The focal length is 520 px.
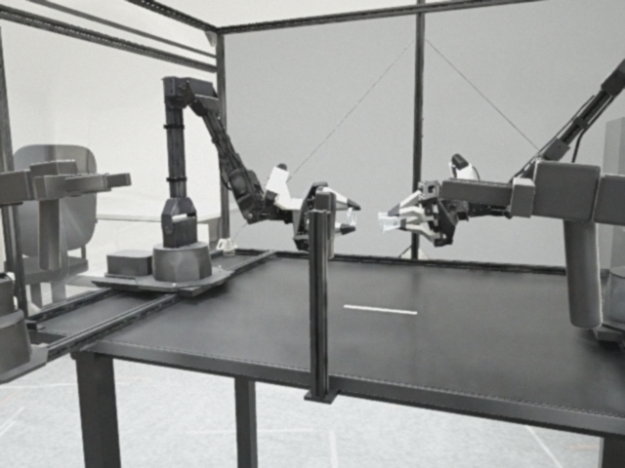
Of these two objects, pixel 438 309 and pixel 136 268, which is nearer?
pixel 438 309

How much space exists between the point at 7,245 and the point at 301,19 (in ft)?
3.076

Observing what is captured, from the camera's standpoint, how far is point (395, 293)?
45.41 inches

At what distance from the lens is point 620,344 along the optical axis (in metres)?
0.813

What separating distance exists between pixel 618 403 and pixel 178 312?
76.0cm

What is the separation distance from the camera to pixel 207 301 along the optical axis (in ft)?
3.643

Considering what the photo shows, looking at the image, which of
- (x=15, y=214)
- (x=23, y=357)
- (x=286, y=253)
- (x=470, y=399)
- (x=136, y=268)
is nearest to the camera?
(x=470, y=399)

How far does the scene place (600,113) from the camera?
2.797 ft

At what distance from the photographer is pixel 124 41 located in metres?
1.160

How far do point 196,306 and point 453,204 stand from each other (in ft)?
1.818

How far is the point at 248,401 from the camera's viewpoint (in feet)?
5.239

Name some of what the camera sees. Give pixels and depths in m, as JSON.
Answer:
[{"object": "clear plastic cup", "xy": [395, 222], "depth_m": 0.994}]

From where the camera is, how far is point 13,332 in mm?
699

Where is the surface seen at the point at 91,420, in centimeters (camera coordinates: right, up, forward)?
(-43.1, -36.5, 101.2)

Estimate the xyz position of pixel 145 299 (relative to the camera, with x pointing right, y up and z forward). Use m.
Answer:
(-0.365, -0.144, 1.131)

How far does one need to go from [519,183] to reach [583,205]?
2.25 inches

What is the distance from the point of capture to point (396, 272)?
1.358 meters

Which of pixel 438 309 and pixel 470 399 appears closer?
pixel 470 399
